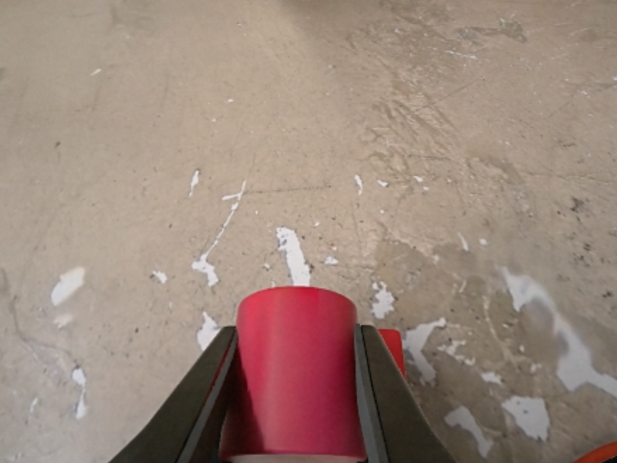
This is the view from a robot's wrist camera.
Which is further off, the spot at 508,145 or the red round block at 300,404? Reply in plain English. The spot at 508,145 is the more distant one.
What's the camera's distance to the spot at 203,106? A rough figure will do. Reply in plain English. The camera is 25 centimeters from the spot at 203,106.
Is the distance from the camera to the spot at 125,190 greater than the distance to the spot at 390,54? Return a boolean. false
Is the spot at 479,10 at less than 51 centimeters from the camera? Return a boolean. true
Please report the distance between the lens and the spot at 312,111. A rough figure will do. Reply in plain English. Looks like 24 centimeters.
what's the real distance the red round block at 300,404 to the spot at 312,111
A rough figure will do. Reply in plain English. Somewhere around 19 centimeters.
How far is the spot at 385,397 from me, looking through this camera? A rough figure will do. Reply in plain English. Somewhere near 7 centimeters.
